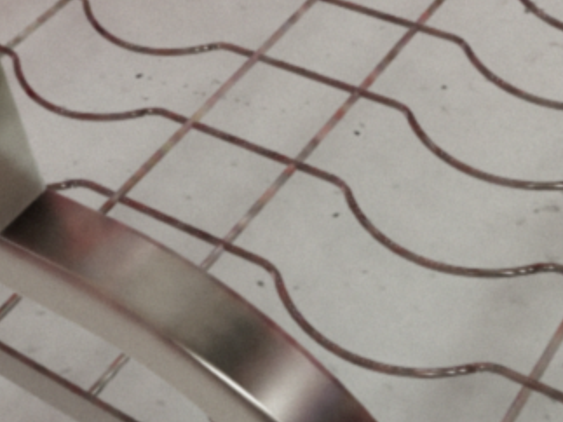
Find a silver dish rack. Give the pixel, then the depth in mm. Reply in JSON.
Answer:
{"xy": [152, 297], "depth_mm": 140}

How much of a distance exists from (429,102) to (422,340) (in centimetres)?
10.3

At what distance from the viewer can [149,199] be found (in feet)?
1.21

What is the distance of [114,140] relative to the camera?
39.0cm

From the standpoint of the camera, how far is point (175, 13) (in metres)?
0.44

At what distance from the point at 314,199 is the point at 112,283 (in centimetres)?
22.2

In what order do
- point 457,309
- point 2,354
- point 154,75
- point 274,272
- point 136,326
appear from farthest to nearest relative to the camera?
point 154,75 → point 457,309 → point 274,272 → point 2,354 → point 136,326

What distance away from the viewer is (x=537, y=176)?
1.170 feet

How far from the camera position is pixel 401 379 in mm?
309

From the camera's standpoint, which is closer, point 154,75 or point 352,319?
point 352,319

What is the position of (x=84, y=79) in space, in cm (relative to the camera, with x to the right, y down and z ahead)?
(-7.4, -5.0, 41.6)

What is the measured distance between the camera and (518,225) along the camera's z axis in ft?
1.13

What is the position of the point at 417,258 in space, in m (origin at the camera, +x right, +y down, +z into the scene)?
(0.033, 0.012, 0.268)

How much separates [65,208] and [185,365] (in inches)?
1.15

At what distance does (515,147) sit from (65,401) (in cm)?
20.1

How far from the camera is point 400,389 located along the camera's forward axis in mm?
306

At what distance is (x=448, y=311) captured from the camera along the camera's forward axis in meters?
0.32

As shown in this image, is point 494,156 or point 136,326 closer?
point 136,326
